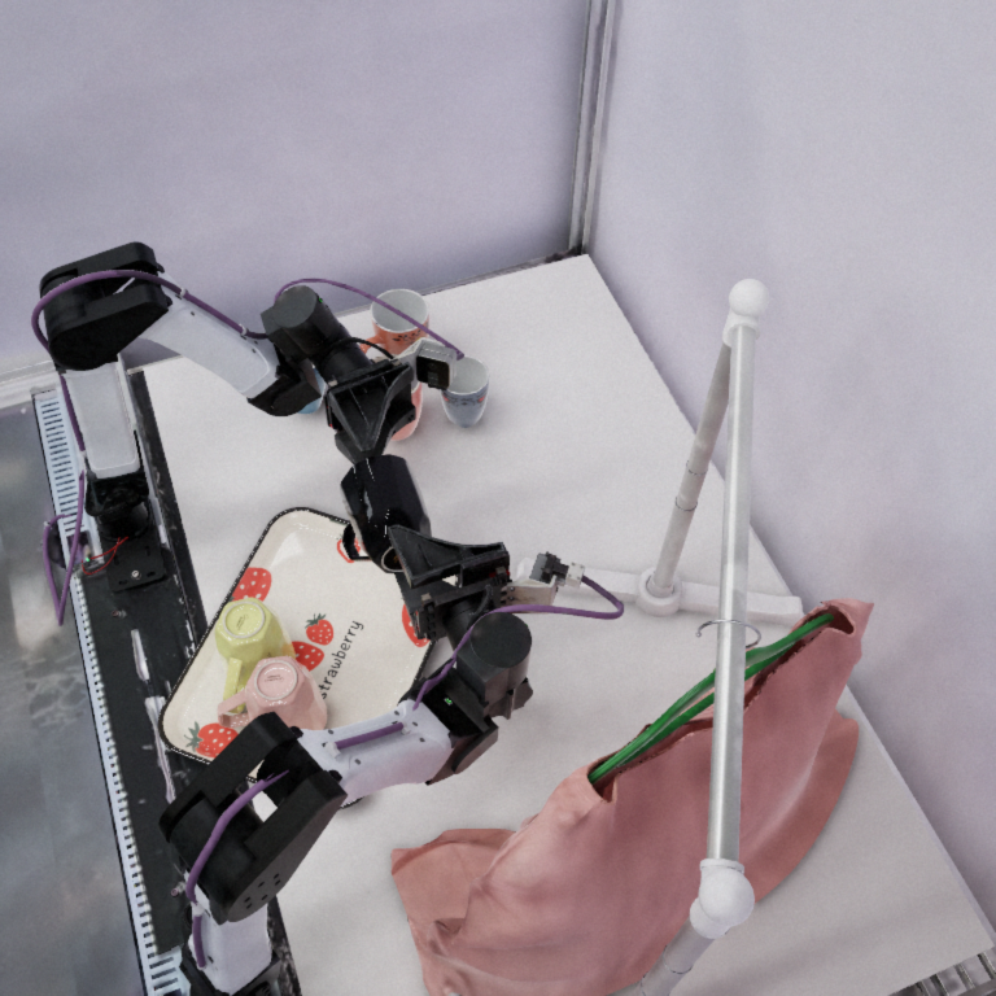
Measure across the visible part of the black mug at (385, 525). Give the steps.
Real span ≈ 12.9 cm
Opposite edges: (382, 455), (388, 573)
Span in pixels = sqrt((388 - 382)^2 + (573 - 455)^2) = 118 px
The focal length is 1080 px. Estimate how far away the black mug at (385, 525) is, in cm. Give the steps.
Depth = focal length * real span / span in pixels = 1080 * 12.9 / 118 = 118.1 cm
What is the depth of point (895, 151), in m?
0.970
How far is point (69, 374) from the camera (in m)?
1.125
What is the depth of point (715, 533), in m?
1.423
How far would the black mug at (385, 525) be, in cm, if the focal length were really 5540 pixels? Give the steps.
Depth = focal length * real span / span in pixels = 5540 * 12.9 / 118 = 605.6 cm
